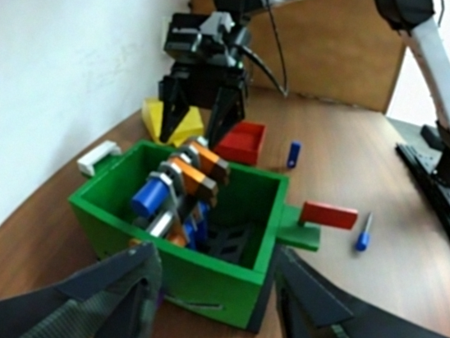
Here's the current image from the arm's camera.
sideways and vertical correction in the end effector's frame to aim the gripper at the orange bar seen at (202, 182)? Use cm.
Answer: Aligning the claw with the orange bar seen at (202, 182) in the gripper's frame takes 2.0 centimetres to the left and 1.5 centimetres down.
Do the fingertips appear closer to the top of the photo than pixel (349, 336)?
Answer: Yes.
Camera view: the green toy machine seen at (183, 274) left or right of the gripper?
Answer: Hmm, left.
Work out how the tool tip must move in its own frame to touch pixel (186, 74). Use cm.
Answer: The hand-frame displacement from the fingertips to pixel (186, 74) is 6.0 centimetres to the left, 7.2 centimetres up and 23.5 centimetres forward.
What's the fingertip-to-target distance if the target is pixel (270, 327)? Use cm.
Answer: 18.1 centimetres in a straight line.
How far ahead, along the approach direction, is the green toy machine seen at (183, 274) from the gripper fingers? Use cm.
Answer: Roughly 5.4 centimetres.
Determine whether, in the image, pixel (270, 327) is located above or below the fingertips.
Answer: In the image, pixel (270, 327) is below the fingertips.
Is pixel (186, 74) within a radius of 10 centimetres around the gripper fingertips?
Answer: no
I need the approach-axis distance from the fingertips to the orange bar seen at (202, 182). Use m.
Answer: The orange bar seen at (202, 182): 0.098 metres.
